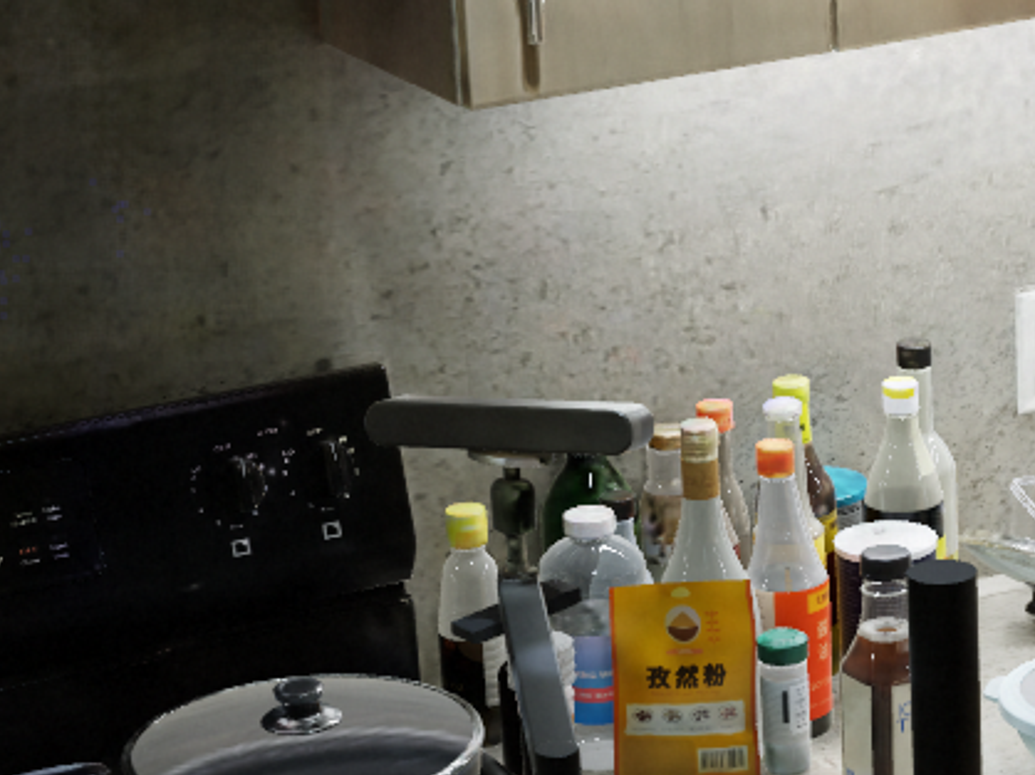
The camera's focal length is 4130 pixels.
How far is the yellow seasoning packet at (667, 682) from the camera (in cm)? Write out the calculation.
Actual size ≈ 11.2 cm
Edge pixels: (614, 684), (754, 679)
Apparent size = √((754 - 614)² + (684 - 679)²) = 140 px
Depth = focal length · actual size / apparent size = 4130 · 11.2 / 140 = 330.4 cm
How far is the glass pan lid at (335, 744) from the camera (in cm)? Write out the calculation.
Actual size ≈ 26.9 cm
Edge pixels: (121, 759), (482, 735)
Apparent size = √((482 - 121)² + (759 - 735)²) = 362 px
Depth = focal length · actual size / apparent size = 4130 · 26.9 / 362 = 306.9 cm
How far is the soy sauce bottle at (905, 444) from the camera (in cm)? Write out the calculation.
Actual size ≈ 12.3 cm
Edge pixels: (905, 376), (905, 522)
Apparent size = 522 - 376 = 146 px
Depth = focal length · actual size / apparent size = 4130 · 12.3 / 146 = 347.9 cm
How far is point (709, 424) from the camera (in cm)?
327.6
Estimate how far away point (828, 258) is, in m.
3.558
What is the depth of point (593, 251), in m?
3.443
